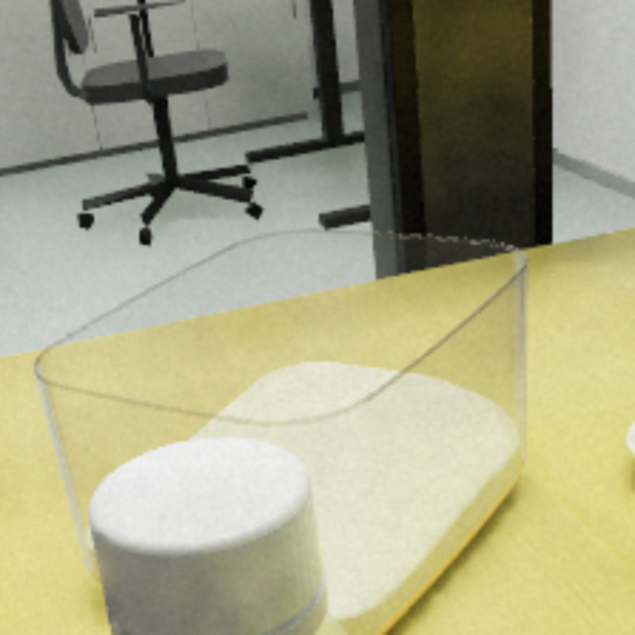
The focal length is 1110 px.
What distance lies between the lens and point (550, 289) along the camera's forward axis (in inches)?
31.75

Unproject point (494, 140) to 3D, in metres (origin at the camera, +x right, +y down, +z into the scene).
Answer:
(0.151, -0.149, 1.001)

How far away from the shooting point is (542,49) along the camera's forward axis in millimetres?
990

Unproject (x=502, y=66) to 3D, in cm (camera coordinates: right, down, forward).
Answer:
(15.4, -20.7, 98.2)

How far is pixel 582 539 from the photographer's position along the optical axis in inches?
19.99

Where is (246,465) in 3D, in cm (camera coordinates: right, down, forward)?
(-1.0, 2.0, 15.1)

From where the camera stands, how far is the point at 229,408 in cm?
59.1

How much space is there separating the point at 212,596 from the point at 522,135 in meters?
0.912

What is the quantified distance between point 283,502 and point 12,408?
60.6 cm

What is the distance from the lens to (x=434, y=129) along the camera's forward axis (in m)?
0.981

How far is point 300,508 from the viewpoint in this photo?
5.58 inches

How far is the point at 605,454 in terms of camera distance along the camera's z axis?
0.579m

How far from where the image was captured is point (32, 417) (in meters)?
0.698

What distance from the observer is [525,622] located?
0.455 metres
